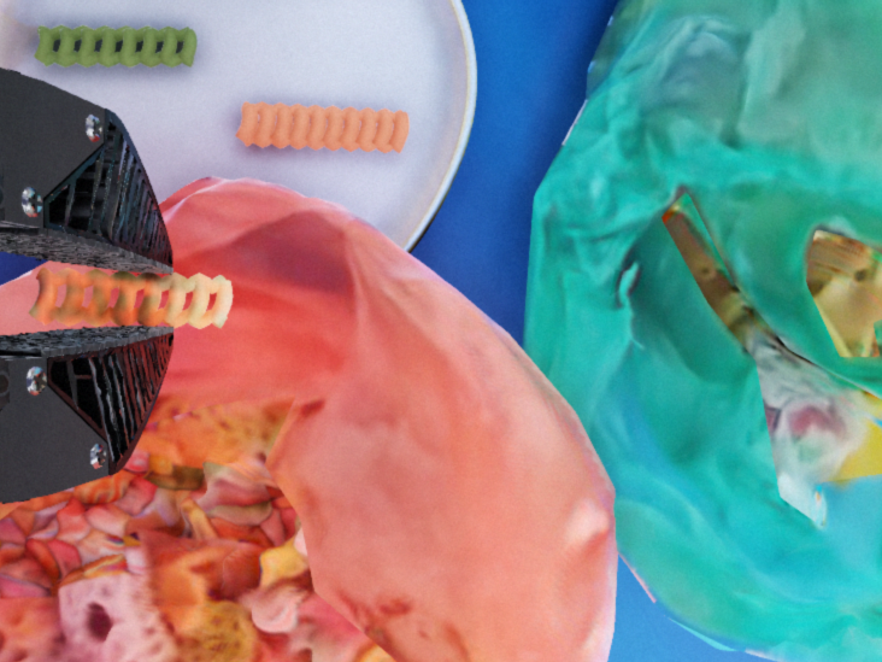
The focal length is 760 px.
gripper translation to the green snack stick near [148, 48]:
1.1 in to the left; 3.3 in up; 2.3 in forward
the orange snack stick near [336, 136] observed depth:
10.3 in
the orange snack stick near [336, 136] lateral side relative to the gripper:
right
the orange snack stick near [336, 136] vertical displacement from fingertip boresight, wrist camera:
2.2 in up
